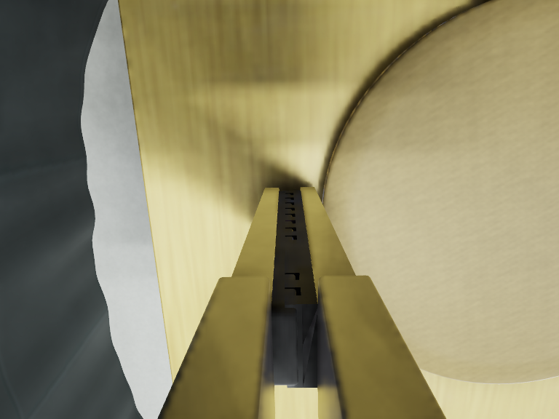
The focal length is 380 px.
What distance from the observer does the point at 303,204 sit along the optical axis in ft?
0.269

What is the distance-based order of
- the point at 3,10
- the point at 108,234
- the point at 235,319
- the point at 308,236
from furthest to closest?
the point at 108,234 → the point at 3,10 → the point at 308,236 → the point at 235,319

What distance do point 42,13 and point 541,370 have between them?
75.0cm

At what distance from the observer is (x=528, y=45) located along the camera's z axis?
82 millimetres

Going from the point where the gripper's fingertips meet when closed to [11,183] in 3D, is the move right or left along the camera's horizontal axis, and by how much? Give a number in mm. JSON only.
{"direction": "left", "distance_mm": 434}

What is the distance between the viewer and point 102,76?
80.6 cm

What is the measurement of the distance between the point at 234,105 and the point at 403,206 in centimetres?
4.8

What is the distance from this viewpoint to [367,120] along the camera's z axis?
0.288 ft

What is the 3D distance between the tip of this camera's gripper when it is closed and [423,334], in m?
0.050

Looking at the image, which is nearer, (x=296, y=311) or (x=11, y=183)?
(x=296, y=311)

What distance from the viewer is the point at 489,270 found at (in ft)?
0.323

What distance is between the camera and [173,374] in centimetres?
11.5

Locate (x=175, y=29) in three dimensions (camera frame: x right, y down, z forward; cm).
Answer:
(-2.4, -4.1, 8.6)

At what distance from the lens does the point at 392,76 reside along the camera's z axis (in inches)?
3.34

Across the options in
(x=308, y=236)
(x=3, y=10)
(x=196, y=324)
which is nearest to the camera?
(x=308, y=236)

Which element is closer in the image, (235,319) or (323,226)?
(235,319)

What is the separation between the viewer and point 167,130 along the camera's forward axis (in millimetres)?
93

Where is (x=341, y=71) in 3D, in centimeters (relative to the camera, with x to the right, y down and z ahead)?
(1.4, -3.2, 8.8)

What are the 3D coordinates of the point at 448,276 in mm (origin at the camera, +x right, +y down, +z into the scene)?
(44, 18, 99)

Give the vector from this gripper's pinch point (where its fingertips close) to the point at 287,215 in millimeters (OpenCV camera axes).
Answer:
(-1, 1, -21)

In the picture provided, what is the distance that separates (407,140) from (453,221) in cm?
2.4

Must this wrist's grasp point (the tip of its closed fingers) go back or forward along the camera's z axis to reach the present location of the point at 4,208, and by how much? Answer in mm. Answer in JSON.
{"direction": "forward", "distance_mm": 504}

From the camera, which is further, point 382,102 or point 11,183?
point 11,183

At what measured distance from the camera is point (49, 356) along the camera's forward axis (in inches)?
28.83

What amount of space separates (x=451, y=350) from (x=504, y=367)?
0.053ft

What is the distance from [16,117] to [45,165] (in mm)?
111
